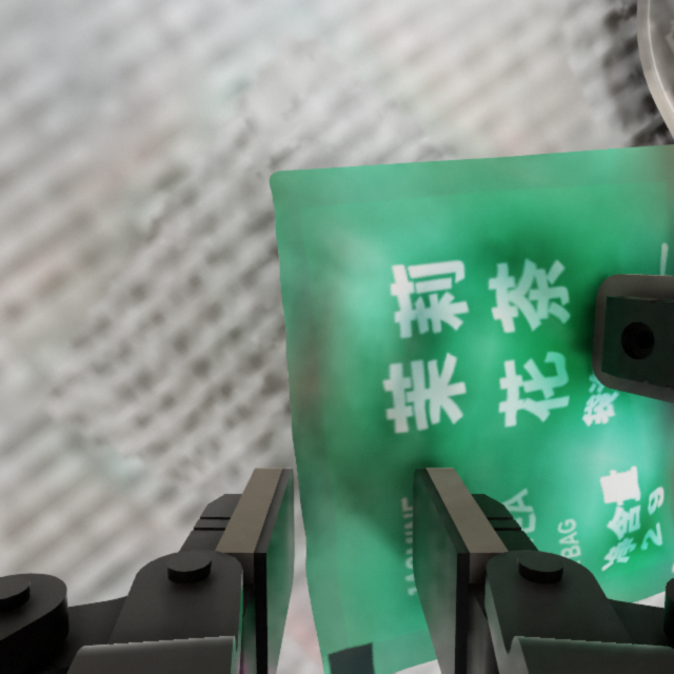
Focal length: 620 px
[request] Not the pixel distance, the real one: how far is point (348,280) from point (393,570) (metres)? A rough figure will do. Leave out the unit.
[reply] 0.06
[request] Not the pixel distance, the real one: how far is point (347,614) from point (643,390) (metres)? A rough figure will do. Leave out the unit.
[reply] 0.07
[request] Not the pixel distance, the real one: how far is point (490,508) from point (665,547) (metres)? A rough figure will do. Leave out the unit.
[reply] 0.06
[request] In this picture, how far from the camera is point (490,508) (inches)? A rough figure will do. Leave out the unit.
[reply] 4
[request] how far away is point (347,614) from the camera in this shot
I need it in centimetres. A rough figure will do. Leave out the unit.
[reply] 12
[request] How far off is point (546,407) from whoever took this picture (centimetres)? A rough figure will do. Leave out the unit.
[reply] 12
